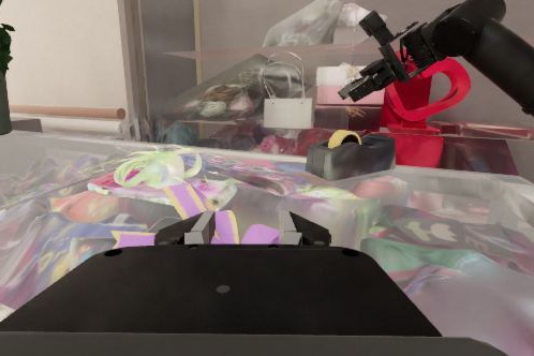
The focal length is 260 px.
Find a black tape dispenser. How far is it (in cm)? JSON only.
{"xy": [353, 160], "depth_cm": 38.6}
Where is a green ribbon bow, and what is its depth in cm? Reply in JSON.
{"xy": [156, 176], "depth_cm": 29.2}
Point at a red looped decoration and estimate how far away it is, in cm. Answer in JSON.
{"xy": [462, 78], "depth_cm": 90.2}
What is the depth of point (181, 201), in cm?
17.9
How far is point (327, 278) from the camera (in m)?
0.062
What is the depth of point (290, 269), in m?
0.066
